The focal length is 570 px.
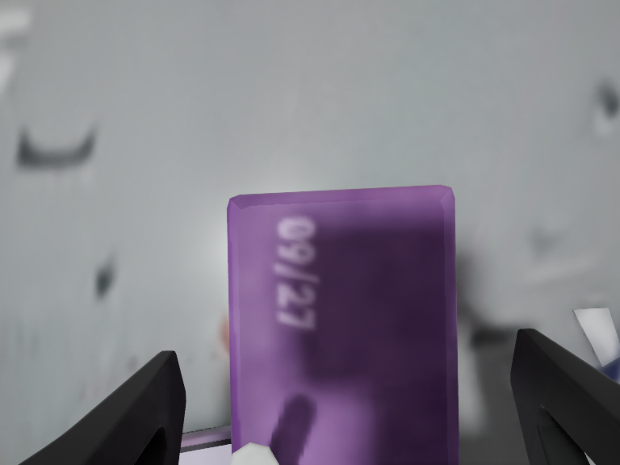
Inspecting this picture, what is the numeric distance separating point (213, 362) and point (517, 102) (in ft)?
0.481

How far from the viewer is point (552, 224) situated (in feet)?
0.671

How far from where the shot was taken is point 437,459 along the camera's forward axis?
9.8 cm

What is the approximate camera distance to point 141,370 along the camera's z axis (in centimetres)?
10.4

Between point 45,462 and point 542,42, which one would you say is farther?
point 542,42

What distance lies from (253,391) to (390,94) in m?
0.139

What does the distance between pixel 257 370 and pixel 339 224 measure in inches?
1.20

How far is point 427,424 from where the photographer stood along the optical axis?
0.099 metres

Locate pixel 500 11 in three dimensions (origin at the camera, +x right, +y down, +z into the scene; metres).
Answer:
(0.071, -0.082, 0.210)

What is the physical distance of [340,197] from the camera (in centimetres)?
10.2

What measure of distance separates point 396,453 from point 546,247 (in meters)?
0.131

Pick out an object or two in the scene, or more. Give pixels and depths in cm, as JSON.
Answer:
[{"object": "white paper scrap", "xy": [605, 340], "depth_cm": 19.9}]

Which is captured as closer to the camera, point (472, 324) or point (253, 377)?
point (253, 377)

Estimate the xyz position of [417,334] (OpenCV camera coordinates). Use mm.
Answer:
(19, 18, 100)

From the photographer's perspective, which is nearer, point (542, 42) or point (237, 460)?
point (237, 460)

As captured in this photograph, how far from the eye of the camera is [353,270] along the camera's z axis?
10.1 cm

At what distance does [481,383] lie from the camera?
202 millimetres

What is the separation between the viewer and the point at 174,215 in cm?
21.1
